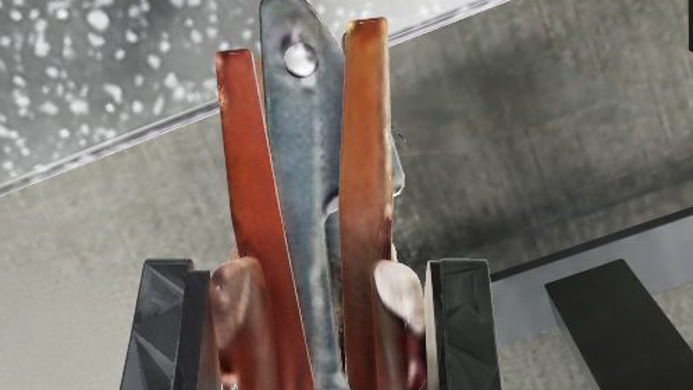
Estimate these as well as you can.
**Which one is deeper in the image, the spot at pixel column 473, row 251 or the spot at pixel column 291, row 204?**
spot at pixel column 473, row 251

**The staple remover at column 329, row 137 is how far from the camera in centimeters?**
12.9

**Does the spot at pixel column 471, row 386 or the spot at pixel column 436, row 241 sit farther from the camera?**
spot at pixel column 436, row 241

**Find which of the spot at pixel column 317, row 145 and the spot at pixel column 600, row 7 lies farther from the camera.**
spot at pixel column 600, row 7

